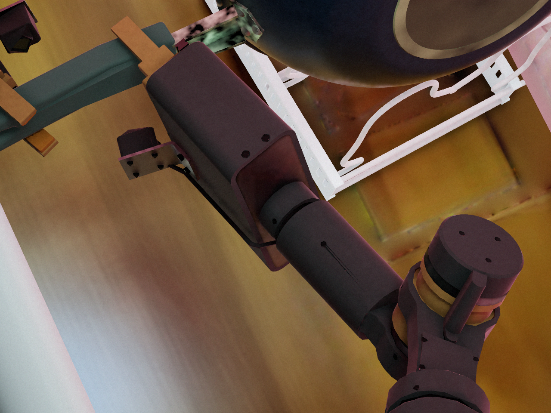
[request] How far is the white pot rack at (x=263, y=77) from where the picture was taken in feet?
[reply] 5.3
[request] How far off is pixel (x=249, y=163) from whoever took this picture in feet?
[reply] 3.9
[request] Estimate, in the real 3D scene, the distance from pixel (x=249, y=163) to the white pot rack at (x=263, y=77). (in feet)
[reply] 1.4
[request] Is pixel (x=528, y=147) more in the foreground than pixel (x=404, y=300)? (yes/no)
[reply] No.
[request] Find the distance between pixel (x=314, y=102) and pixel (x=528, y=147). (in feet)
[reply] 0.6
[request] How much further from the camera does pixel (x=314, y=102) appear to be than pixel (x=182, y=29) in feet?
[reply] 1.1
